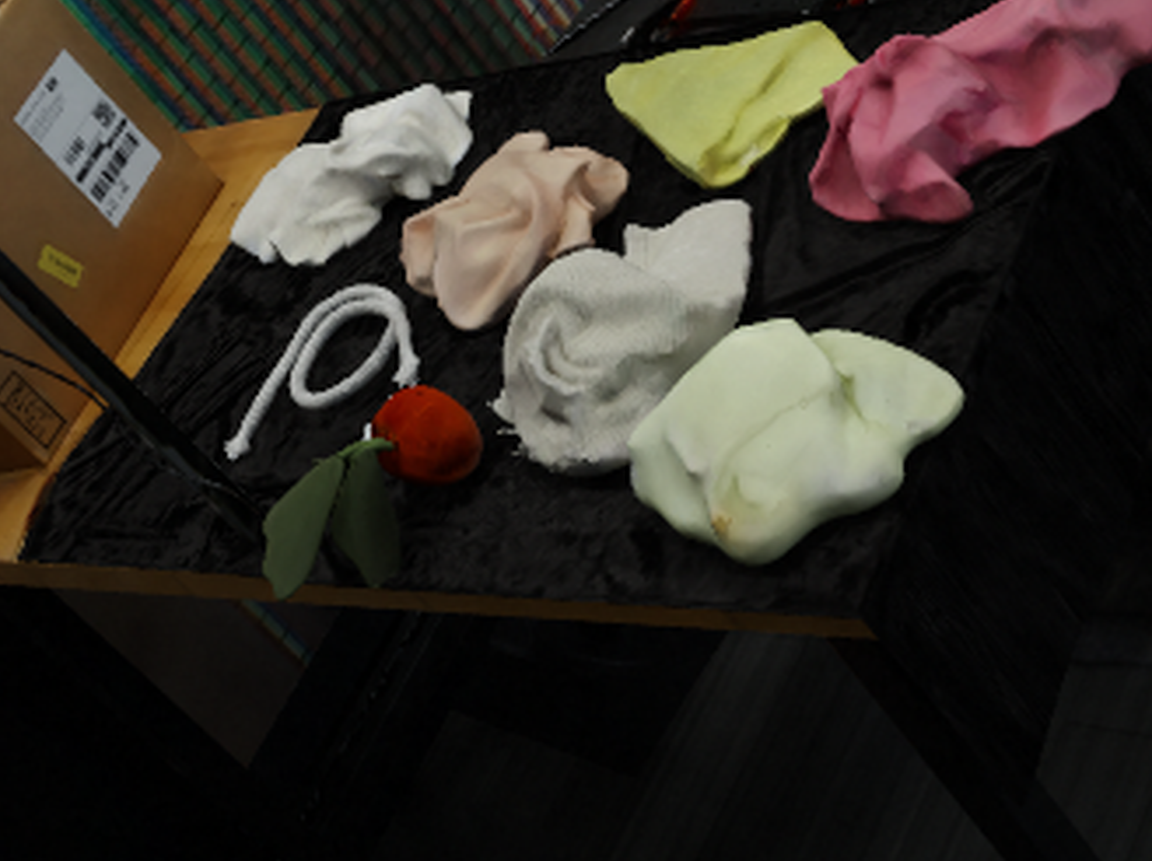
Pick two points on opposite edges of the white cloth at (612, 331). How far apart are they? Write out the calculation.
Physical span ≈ 24.0 cm
Opposite edges: (520, 451), (711, 203)
Span in pixels = √((711 − 520)² + (451 − 203)²) = 313 px
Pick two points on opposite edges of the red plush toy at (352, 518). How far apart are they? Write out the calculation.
Physical span ≈ 19.1 cm
Opposite edges: (277, 601), (458, 404)
Span in pixels = √((458 − 277)² + (601 − 404)²) = 268 px
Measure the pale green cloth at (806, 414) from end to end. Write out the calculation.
Physical span ≈ 17.6 cm
Opposite edges: (693, 538), (876, 339)
Span in pixels = √((876 − 693)² + (538 − 339)²) = 270 px
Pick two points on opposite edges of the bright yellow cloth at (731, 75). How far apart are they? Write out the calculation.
Physical span ≈ 14.9 cm
Opposite edges: (655, 146), (784, 28)
Span in pixels = √((784 − 655)² + (146 − 28)²) = 175 px
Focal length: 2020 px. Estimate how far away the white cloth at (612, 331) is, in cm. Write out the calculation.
Depth = focal length × physical span / span in pixels = 2020 × 24.0 / 313 = 154.9 cm
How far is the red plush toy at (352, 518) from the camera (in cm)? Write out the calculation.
Depth = focal length × physical span / span in pixels = 2020 × 19.1 / 268 = 144.0 cm
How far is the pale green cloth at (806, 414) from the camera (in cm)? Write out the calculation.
Depth = focal length × physical span / span in pixels = 2020 × 17.6 / 270 = 131.7 cm
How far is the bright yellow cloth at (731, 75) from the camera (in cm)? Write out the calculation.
Depth = focal length × physical span / span in pixels = 2020 × 14.9 / 175 = 172.0 cm
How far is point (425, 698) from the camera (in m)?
2.412
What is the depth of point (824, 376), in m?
1.261
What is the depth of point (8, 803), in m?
2.274
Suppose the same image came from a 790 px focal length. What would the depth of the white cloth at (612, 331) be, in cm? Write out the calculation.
Depth = focal length × physical span / span in pixels = 790 × 24.0 / 313 = 60.6 cm
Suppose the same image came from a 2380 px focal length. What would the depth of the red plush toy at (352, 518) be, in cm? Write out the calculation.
Depth = focal length × physical span / span in pixels = 2380 × 19.1 / 268 = 169.6 cm
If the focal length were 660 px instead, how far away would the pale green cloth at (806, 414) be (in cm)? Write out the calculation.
Depth = focal length × physical span / span in pixels = 660 × 17.6 / 270 = 43.0 cm
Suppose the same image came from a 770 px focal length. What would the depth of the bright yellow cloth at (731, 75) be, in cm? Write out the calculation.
Depth = focal length × physical span / span in pixels = 770 × 14.9 / 175 = 65.6 cm
